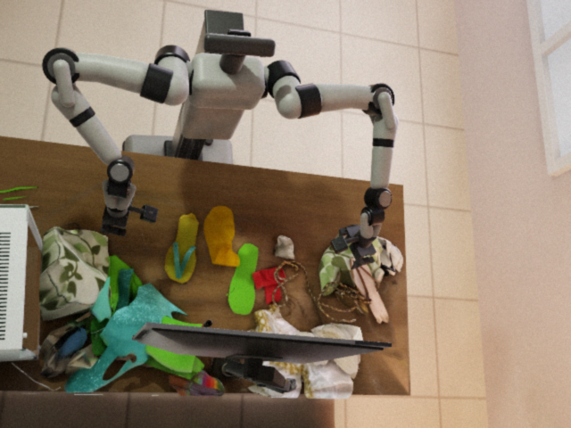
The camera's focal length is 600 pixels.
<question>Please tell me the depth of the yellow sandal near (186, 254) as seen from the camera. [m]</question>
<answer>1.9</answer>
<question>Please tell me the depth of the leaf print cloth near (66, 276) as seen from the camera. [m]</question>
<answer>1.6</answer>
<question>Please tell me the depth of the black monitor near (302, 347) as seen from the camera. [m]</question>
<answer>1.3</answer>
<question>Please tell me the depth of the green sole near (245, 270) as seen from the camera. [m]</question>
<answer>2.0</answer>
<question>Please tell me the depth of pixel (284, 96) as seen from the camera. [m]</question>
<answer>1.6</answer>
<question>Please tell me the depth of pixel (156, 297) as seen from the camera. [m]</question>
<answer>1.8</answer>
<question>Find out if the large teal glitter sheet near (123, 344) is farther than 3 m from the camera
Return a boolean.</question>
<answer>false</answer>
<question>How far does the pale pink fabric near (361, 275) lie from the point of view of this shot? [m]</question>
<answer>2.0</answer>
